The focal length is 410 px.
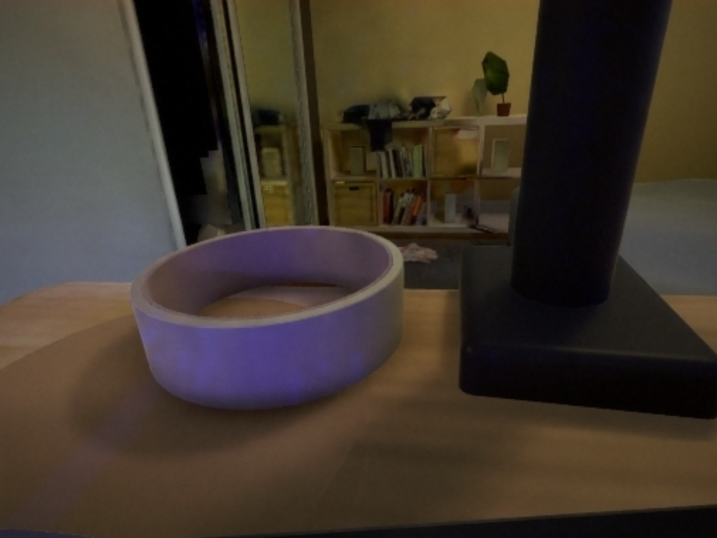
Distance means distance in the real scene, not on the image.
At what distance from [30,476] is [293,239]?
0.363 feet

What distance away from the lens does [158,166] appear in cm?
133.1

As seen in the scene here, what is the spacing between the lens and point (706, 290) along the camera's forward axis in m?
0.73

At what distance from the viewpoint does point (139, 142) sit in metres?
1.26

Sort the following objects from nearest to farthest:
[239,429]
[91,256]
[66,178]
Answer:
[239,429]
[66,178]
[91,256]

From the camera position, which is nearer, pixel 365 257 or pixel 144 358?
pixel 144 358

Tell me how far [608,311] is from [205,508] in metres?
0.11

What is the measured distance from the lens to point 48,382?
12.1cm

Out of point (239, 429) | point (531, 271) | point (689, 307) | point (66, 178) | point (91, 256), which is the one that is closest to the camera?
point (239, 429)

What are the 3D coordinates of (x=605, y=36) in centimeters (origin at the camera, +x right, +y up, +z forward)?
(5.6, 5.2, 9.2)

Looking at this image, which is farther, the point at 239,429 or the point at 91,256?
the point at 91,256

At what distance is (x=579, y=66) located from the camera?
0.10 metres

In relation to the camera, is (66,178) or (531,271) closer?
(531,271)

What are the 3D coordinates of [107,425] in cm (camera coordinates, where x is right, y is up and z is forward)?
(-6.3, -3.9, 10.3)

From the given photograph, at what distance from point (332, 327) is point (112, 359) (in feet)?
0.26

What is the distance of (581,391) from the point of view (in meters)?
0.10

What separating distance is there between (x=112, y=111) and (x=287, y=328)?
133.5 centimetres

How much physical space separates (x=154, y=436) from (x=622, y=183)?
133 mm

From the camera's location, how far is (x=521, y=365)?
100 mm

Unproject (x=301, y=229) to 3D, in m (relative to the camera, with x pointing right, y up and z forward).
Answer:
(-0.024, 0.017, 0.171)

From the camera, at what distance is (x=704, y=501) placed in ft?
0.25

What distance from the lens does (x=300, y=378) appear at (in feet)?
0.34

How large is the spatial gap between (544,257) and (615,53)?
0.05 metres
